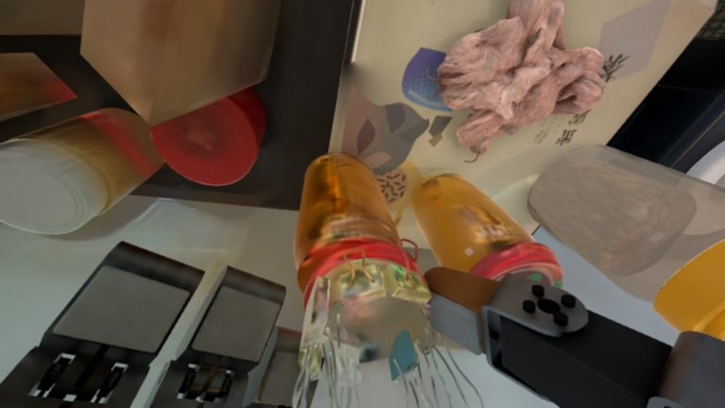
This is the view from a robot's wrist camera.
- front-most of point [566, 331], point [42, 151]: point [566, 331]
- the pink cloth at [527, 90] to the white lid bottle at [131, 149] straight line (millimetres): 350
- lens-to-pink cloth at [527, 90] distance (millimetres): 198
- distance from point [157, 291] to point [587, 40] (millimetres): 334
